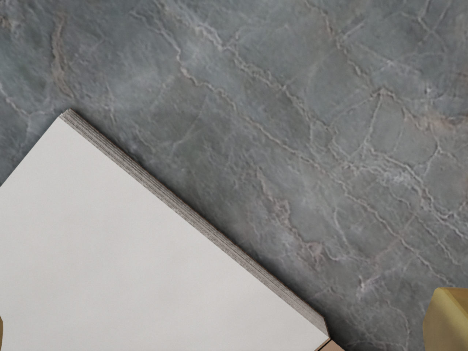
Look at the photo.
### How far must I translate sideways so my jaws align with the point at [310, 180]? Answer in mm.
It comes to 34 millimeters to the right.

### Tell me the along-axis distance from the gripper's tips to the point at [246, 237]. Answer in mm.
Around 92 millimeters to go.

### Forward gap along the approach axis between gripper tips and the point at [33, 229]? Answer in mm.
Something like 81 millimeters.

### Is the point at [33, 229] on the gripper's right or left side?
Left, no doubt.

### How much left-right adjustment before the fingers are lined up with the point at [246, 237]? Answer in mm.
About 8 millimeters to the right.

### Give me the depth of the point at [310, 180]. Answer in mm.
The camera is 213 millimeters from the point at [310, 180].

